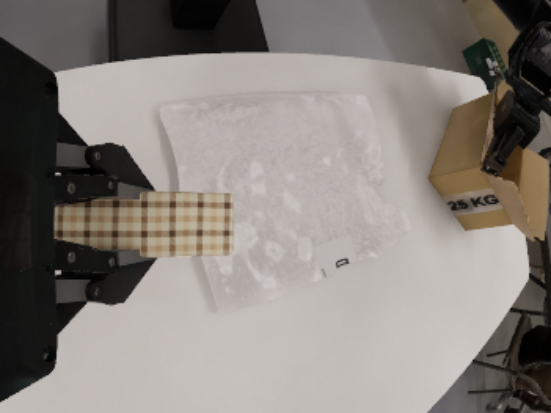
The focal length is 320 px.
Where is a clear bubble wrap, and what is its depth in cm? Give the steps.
Pixel: (299, 173)
Edge pixels: (258, 92), (318, 281)
Size in the image = sqrt((318 - 258)^2 + (281 - 92)^2) = 198 px
True size ≈ 21.0 cm
Distance from the camera = focal length * true size / size in the image = 320 * 21.0 / 198 = 33.9 cm
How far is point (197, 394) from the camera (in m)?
0.267
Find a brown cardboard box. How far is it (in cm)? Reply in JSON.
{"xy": [463, 167], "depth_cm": 43.3}
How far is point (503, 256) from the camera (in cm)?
63.6
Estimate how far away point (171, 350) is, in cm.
26.4
